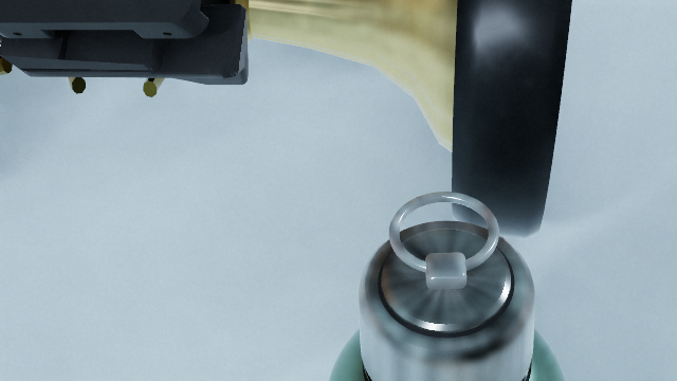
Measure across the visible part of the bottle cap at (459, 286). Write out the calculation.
True size ~ 4.4 cm
Endpoints: (358, 286), (534, 286)
Size in pixels = 534 - 358 = 176 px
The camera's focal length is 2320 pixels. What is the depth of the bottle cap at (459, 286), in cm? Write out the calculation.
Distance from the camera = focal length * true size / size in pixels = 2320 * 4.4 / 176 = 58.0 cm
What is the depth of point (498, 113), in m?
0.67
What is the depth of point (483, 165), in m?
0.68
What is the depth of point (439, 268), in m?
0.57
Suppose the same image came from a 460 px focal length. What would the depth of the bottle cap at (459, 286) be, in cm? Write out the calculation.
Distance from the camera = focal length * true size / size in pixels = 460 * 4.4 / 176 = 11.5 cm
